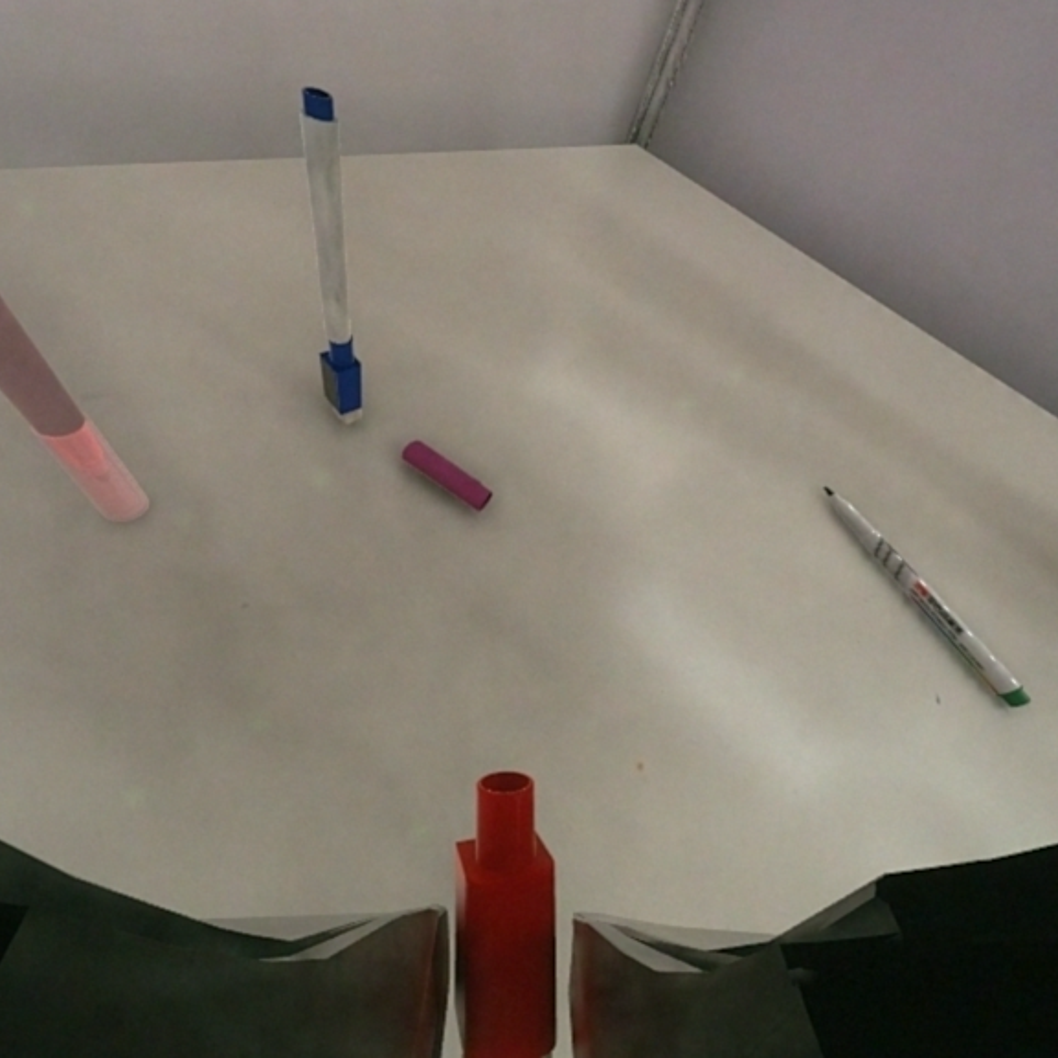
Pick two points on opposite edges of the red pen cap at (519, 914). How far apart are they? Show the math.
Real size ~ 1.5 cm
Endpoints: (455, 914), (556, 914)
Size in pixels = 556 - 455 = 101 px
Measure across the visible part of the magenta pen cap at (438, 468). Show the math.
Real size ~ 4.3 cm
Endpoints: (406, 446), (488, 502)
Size in pixels = sqrt((488 - 406)**2 + (502 - 446)**2) = 99 px
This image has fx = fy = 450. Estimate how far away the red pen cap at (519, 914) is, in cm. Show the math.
Distance = focal length * real size / size in pixels = 450 * 1.5 / 101 = 6.7 cm
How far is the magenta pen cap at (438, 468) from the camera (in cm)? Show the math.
Distance = focal length * real size / size in pixels = 450 * 4.3 / 99 = 19.5 cm
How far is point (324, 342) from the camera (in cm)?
23.0
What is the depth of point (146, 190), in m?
0.258
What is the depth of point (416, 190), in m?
0.348
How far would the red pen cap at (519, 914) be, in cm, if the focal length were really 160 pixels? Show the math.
Distance = focal length * real size / size in pixels = 160 * 1.5 / 101 = 2.4 cm
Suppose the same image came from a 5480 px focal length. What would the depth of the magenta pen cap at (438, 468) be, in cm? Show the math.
Distance = focal length * real size / size in pixels = 5480 * 4.3 / 99 = 238.0 cm
